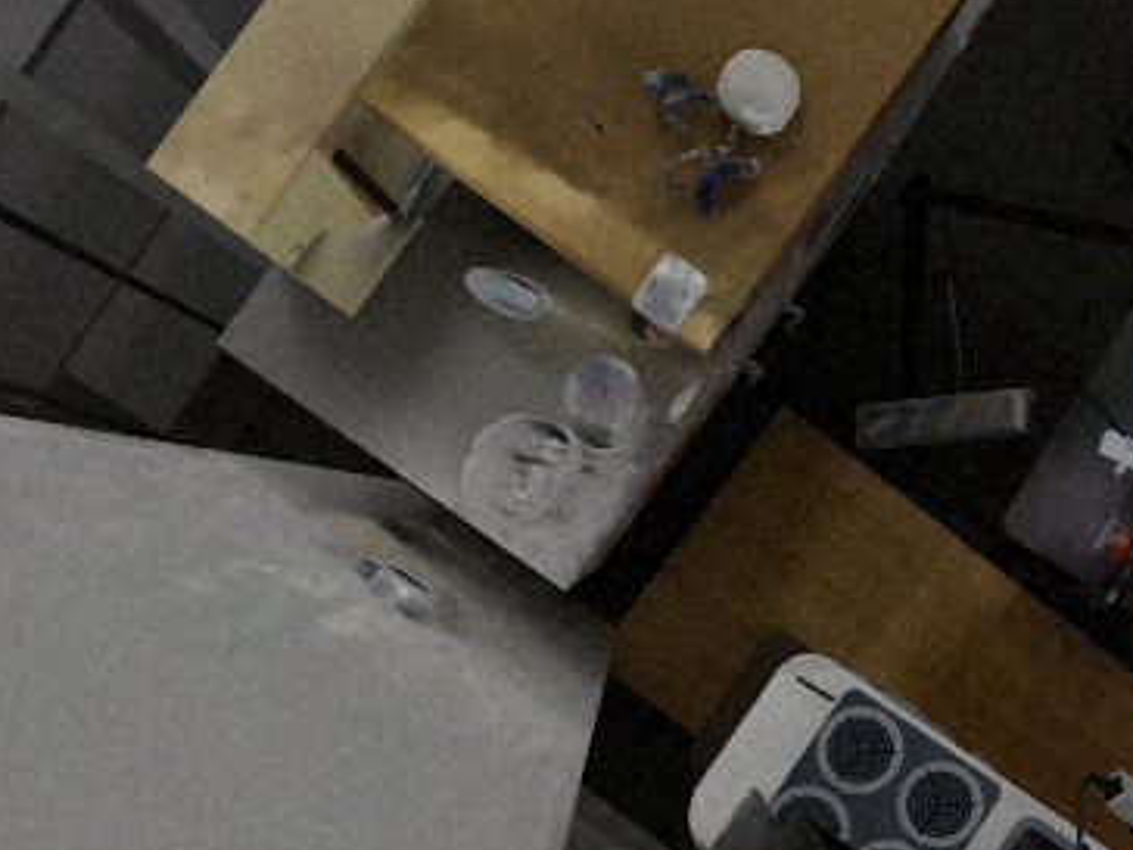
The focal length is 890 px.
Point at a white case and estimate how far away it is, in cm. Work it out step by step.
Location: (655, 297)
Edge pixels: (650, 319), (690, 266)
Size in pixels = sqrt((690 - 650)^2 + (319 - 266)^2) = 66 px
Real size ≈ 5.0 cm
Depth = focal length * real size / size in pixels = 890 * 5.0 / 66 = 67.4 cm
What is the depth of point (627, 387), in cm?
78.2
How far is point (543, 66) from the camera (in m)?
0.689
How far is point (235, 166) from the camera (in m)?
0.692
